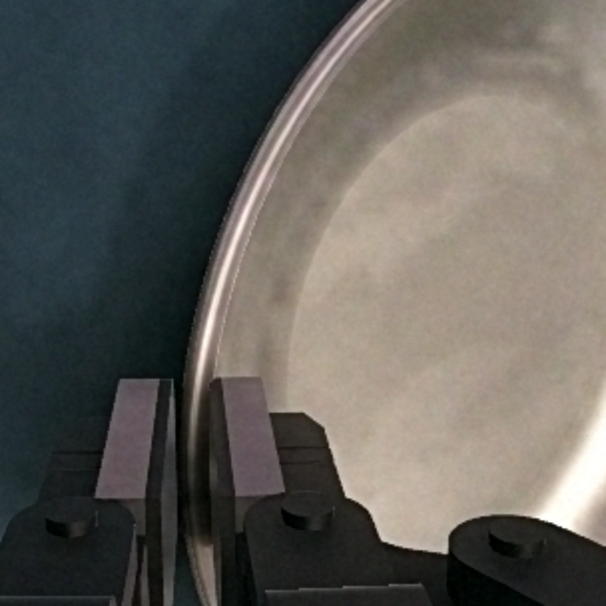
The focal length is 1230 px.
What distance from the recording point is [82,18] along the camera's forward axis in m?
0.15

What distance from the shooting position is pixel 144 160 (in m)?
0.16

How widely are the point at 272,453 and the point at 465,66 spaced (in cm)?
8.4

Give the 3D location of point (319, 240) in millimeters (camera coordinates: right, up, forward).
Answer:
(2, 9, 180)

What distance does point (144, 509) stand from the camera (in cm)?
12.2

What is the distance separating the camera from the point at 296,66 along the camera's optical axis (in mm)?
173

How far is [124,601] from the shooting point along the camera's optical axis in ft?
0.34

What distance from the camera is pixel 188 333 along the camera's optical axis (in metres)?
0.17

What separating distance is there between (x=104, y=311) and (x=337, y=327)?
0.04 metres

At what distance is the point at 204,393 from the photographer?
0.15 m

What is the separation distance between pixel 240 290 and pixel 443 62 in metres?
0.05

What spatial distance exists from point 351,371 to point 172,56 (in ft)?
0.19

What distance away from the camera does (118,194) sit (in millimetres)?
158

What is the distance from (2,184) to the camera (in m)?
0.15

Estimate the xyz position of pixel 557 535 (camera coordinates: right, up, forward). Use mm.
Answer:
(23, -21, 114)

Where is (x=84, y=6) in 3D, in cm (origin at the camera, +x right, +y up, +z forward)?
(-2.7, 3.6, 14.9)

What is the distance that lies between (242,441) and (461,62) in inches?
3.21
